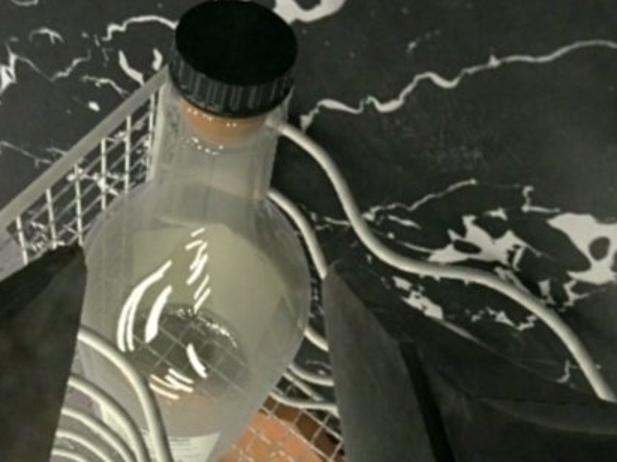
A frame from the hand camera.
Query: What's the z-distance of the point at (83, 26) from the camera? Tell me briefly.
Result: Roughly 0.268 m.
Query: What's the camera's distance to the point at (614, 91)? Tell me briefly.
Result: Close to 0.166 m.
Query: The point at (563, 48) nearer to the lens than the point at (348, 425)? Yes or no?
Result: No.
Query: What's the depth of the point at (246, 88) in this frame? Tell me briefly.
Result: The point at (246, 88) sits about 0.138 m away.
Query: So how far is the point at (246, 88) from the point at (478, 317)? Tell me briefly.
Result: That's roughly 0.154 m.
